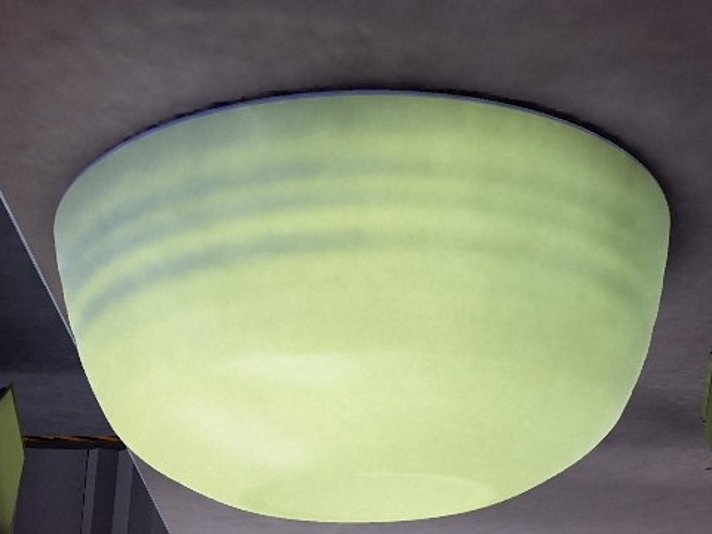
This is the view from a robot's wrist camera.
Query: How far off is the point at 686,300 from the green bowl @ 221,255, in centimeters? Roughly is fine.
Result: Around 14 cm
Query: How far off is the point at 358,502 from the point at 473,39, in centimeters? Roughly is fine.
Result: Around 10 cm
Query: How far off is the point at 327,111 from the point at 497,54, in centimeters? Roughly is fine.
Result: Around 3 cm
